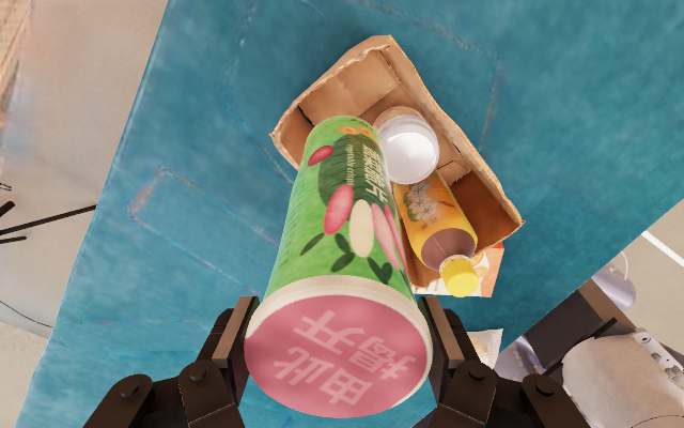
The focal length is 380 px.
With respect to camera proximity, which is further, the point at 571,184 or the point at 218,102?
the point at 571,184

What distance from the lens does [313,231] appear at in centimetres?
15.8

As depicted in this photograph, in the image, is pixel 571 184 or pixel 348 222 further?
pixel 571 184

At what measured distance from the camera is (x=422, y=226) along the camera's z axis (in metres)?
0.385

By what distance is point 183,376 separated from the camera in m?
0.115

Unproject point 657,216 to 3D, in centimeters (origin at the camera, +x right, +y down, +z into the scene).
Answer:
(45.6, 0.4, 54.6)

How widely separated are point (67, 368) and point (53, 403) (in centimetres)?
12.2

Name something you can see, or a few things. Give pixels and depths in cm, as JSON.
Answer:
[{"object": "tea bottle", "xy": [444, 218], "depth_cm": 37.4}, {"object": "black tripod", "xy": [14, 228], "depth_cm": 115.5}, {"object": "clear jar", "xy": [389, 112], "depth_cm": 43.6}]

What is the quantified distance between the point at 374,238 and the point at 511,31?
1.288 feet

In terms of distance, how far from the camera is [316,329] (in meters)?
0.129

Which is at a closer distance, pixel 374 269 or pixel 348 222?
pixel 374 269

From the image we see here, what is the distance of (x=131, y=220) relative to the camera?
1.806ft

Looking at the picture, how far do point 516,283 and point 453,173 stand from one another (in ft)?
0.760

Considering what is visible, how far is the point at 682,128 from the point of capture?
0.484 metres

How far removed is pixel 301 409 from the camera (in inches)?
5.97

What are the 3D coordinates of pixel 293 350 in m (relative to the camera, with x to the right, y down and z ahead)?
(-0.017, 0.049, 0.135)

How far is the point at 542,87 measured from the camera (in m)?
0.459

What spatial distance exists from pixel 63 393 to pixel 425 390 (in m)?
0.705
